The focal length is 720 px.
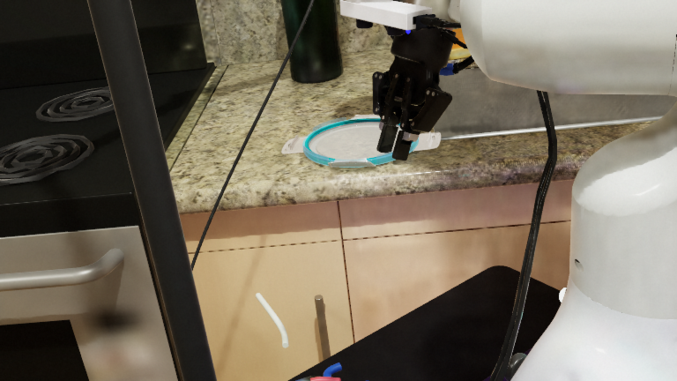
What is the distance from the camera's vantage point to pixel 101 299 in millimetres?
988

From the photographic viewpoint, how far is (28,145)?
3.654ft

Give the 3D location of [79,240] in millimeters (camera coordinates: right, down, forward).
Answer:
(-340, 65, 948)

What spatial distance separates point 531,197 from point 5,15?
1042 mm

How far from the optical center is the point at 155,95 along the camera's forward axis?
1304 mm

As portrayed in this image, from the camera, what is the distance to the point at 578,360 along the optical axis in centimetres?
49.9

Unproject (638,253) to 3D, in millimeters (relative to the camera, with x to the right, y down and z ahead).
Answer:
(190, 40, 456)

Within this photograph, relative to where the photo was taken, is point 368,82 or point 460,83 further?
point 460,83

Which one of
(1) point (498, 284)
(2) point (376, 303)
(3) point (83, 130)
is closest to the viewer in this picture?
(1) point (498, 284)

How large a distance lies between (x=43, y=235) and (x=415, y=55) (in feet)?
1.76

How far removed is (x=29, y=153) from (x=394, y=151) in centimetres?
55.4

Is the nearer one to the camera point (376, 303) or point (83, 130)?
point (376, 303)

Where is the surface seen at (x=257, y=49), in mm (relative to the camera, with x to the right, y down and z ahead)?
(-165, -288, 1476)

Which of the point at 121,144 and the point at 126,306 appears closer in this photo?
the point at 126,306

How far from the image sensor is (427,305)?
853 millimetres

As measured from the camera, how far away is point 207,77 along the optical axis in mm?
1408

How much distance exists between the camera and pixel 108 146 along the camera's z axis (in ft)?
3.56

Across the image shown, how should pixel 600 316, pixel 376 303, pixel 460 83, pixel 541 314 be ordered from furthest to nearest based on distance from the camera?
pixel 460 83
pixel 376 303
pixel 541 314
pixel 600 316

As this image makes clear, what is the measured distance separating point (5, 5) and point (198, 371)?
104.8 centimetres

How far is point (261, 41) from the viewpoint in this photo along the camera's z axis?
1469 millimetres

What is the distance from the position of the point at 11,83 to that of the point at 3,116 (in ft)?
0.63

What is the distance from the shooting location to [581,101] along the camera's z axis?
138.1 centimetres
